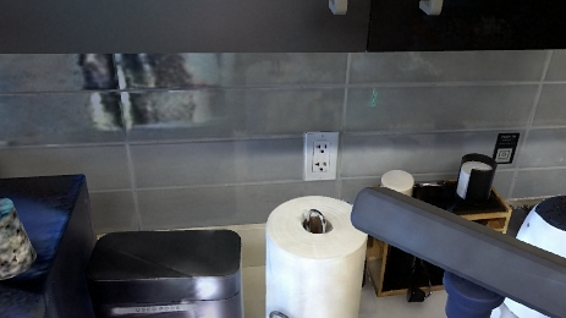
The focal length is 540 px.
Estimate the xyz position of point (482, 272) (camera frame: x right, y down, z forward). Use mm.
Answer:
(114, 65, 299)

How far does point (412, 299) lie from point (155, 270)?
510 millimetres

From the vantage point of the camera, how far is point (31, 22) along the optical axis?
1.784ft

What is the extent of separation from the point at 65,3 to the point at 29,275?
0.341 m

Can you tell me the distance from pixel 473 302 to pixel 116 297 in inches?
26.23

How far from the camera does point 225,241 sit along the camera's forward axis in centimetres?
90.6

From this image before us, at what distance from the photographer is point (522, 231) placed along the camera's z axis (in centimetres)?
54.4

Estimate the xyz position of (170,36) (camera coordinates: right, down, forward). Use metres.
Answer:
(-0.115, -0.128, 0.564)

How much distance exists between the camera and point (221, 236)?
0.916 meters

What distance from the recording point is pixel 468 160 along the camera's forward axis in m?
1.051

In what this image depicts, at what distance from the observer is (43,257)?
0.709 metres

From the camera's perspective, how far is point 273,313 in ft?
2.588

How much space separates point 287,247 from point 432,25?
347mm

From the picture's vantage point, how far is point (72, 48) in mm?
561

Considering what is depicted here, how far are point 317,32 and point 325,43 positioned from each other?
0.016m

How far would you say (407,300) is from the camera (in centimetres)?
106.7

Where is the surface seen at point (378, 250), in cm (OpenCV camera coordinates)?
(19.0, 18.0, 104.8)
